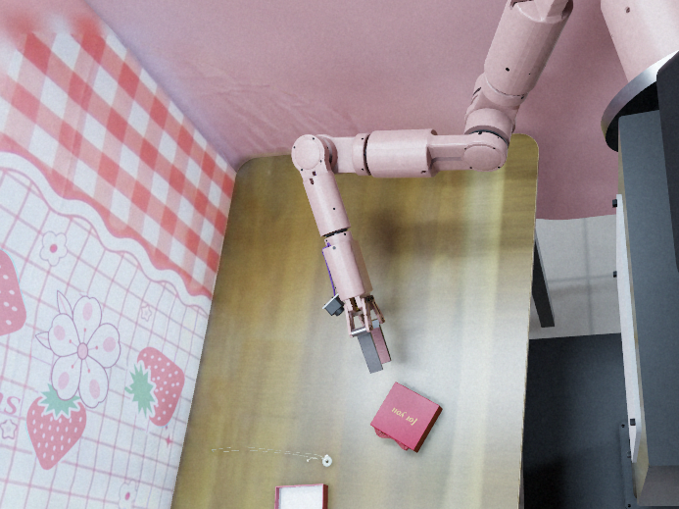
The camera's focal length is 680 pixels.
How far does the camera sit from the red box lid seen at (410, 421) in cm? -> 107.1 cm.
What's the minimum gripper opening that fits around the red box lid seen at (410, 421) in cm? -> 8.9 cm.
